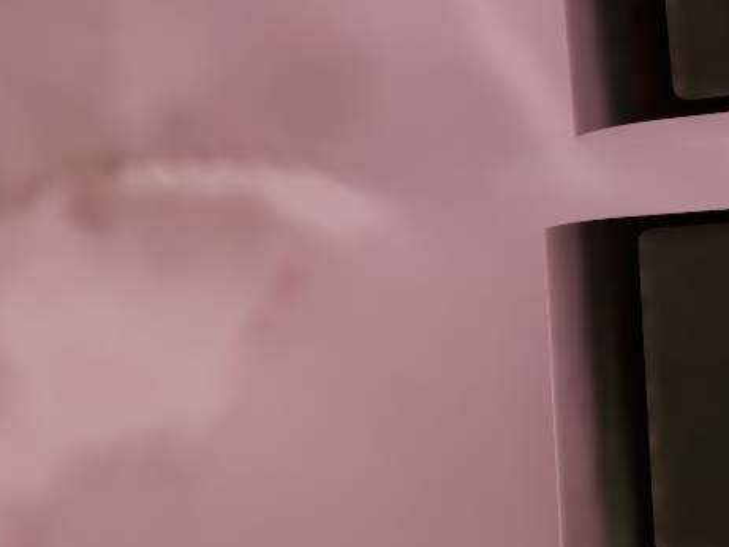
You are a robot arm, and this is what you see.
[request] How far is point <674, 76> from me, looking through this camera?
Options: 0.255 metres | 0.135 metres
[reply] 0.135 metres
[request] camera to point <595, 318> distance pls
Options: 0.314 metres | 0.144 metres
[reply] 0.144 metres
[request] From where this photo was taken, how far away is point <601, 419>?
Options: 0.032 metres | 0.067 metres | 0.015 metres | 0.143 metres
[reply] 0.143 metres
